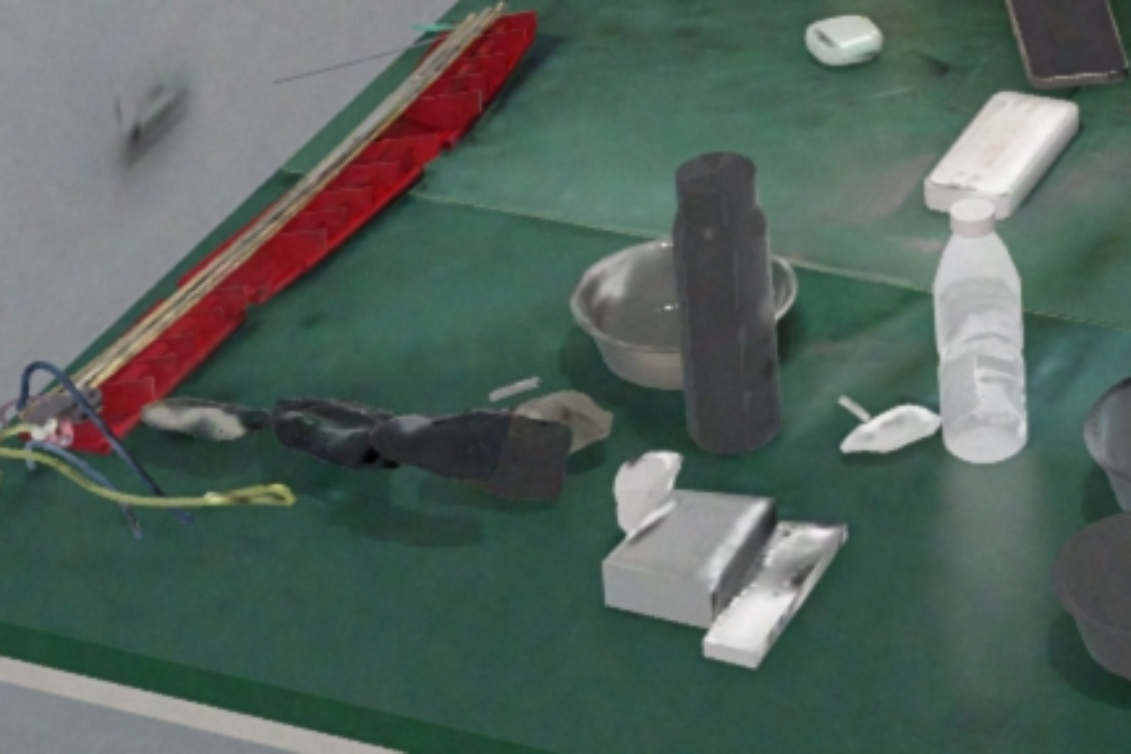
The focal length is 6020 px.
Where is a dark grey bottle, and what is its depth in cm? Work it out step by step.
Position in the image: (716, 336)
Opposite edges: (681, 337), (774, 329)
Apparent size = sqrt((774 - 681)^2 + (337 - 329)^2) = 93 px
Physical size: about 6.3 cm
Distance from the camera = focal length * physical size / apparent size = 6020 * 6.3 / 93 = 407.8 cm
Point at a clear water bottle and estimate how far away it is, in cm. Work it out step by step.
Position in the image: (975, 273)
Opposite edges: (937, 350), (1023, 345)
Apparent size = sqrt((1023 - 937)^2 + (350 - 345)^2) = 86 px
Physical size: about 5.6 cm
Distance from the camera = focal length * physical size / apparent size = 6020 * 5.6 / 86 = 392.0 cm
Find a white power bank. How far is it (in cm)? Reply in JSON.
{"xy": [1024, 140], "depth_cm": 436.3}
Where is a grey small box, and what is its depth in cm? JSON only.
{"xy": [661, 566], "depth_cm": 388.2}
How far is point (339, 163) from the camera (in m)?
4.41
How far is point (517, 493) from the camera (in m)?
4.01
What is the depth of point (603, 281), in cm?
420.9
